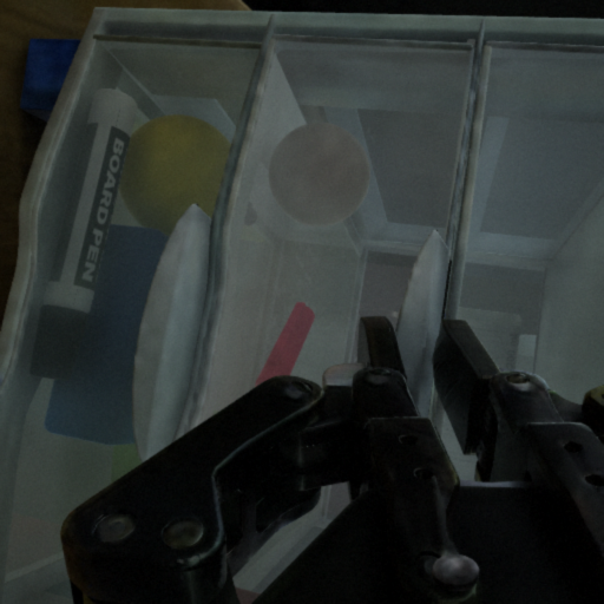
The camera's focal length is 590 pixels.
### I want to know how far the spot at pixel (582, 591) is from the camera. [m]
0.078

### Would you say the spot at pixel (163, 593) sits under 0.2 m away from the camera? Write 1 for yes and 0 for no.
1

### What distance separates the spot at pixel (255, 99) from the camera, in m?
0.215

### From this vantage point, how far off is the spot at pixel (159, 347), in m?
0.187

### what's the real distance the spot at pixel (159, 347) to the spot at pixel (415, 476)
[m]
0.116

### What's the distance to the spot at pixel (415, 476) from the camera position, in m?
0.090

